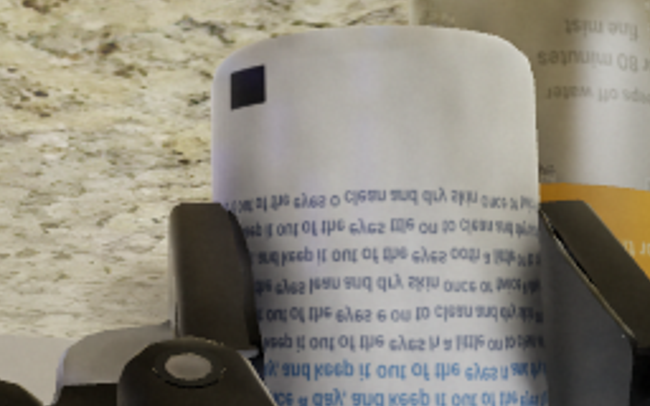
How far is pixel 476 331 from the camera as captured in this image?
15.5 centimetres

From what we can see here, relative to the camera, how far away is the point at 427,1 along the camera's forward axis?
0.284 metres

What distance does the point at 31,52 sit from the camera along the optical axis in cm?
38.6

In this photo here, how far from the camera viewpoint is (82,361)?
0.136 meters

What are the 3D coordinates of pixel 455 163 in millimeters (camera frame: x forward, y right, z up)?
(156, 14, 4)

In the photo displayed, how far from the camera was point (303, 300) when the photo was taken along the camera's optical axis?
0.154 meters

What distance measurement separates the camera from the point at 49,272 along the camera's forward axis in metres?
0.588

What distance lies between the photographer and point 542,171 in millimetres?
259

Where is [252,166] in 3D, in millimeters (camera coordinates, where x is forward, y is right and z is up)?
(160, -8, 4)

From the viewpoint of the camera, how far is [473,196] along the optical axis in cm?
15.6

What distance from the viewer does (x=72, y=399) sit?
0.130m

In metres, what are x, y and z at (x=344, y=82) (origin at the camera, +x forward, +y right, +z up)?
(0.155, 0.002, 0.013)
